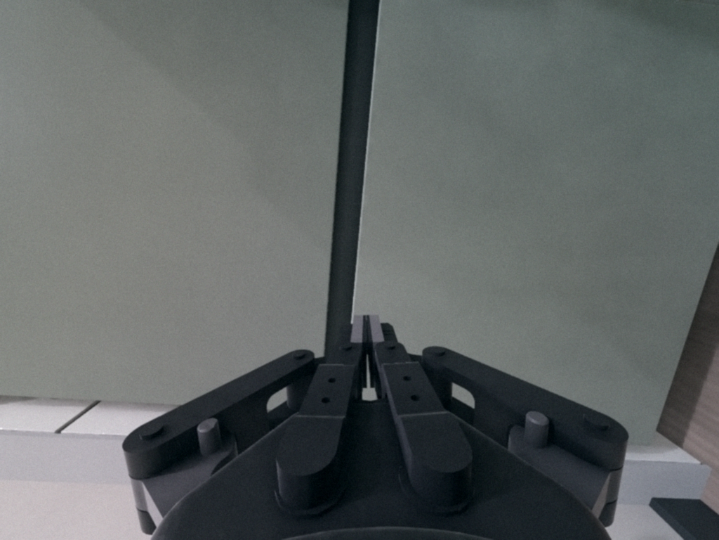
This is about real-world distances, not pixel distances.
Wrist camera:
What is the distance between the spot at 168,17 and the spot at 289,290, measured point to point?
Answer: ~27.8 cm
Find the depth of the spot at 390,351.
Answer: Estimated at 10.9 cm.
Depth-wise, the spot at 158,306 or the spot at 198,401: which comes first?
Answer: The spot at 198,401 is closer.
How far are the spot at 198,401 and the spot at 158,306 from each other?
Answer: approx 28.5 cm
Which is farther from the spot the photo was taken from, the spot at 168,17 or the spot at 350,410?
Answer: The spot at 168,17, it's more distant.
